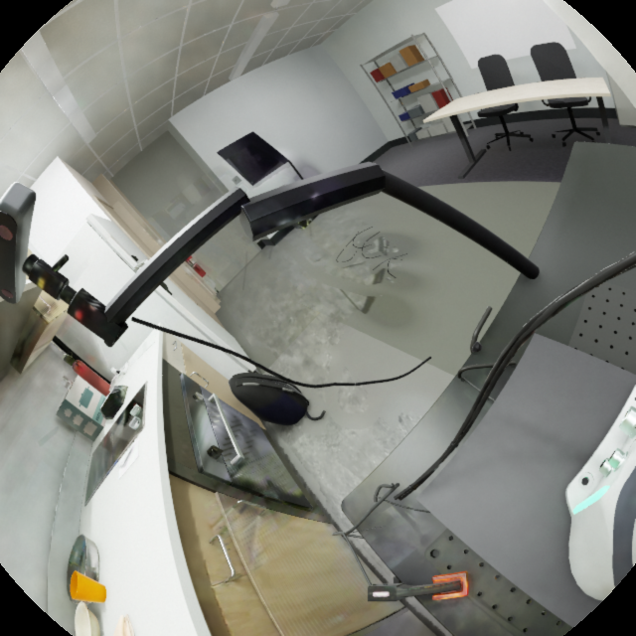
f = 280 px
Please tell me the depth of the drawer seen at [171, 348] as seen from the camera.
around 1.347 metres
Please report the distance between the lens and the oven door seen at [262, 467].
around 0.946 metres
Is the rucksack seen at [255, 395] more distant from the camera than 2 metres? Write 1 for yes and 0 for no.
0
From this vantage point, how far off is the cookware box seen at [81, 393]?
around 0.954 metres
How far back from the lens is the surface at [320, 449]?
around 1.337 metres
Please tell me the depth of the surface at [347, 467] as seen from the camera.
around 1.178 metres
How far is it from the oven door seen at [262, 467] over to the surface at [541, 466]?
around 0.980 metres
I'd like the distance from the camera to the surface at [36, 358].
around 0.946 metres
